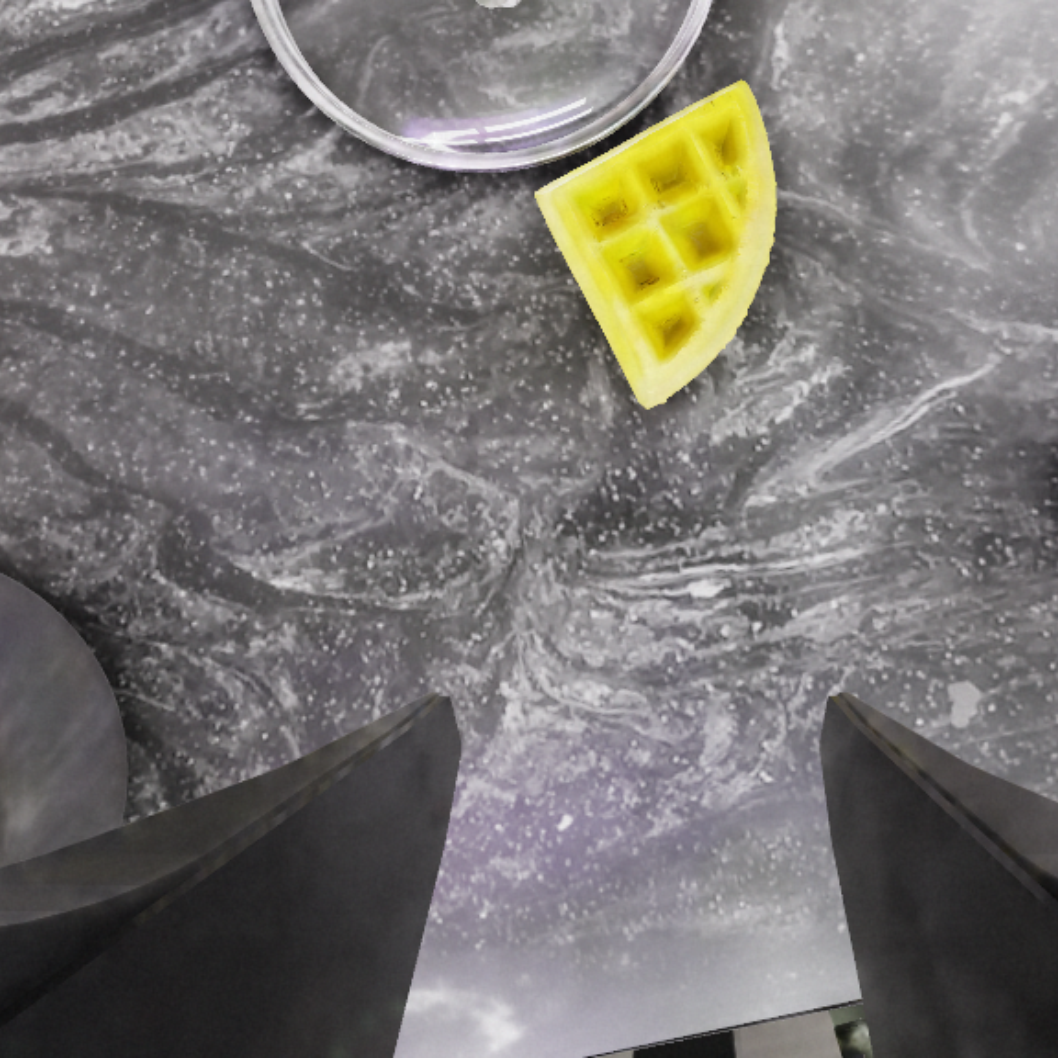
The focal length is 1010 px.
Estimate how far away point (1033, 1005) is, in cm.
6.2
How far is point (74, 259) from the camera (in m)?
0.368
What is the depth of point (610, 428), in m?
0.367
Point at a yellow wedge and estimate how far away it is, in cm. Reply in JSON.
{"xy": [700, 177], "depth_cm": 33.1}
